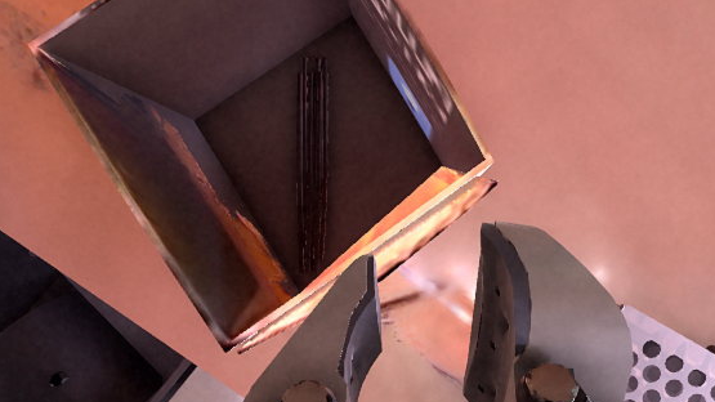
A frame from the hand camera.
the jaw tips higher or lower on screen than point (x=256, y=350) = Higher
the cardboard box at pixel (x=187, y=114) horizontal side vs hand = Left
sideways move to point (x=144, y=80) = 13.2 centimeters left
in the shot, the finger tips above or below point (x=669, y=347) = Above
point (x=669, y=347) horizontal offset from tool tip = 11.0 centimeters right
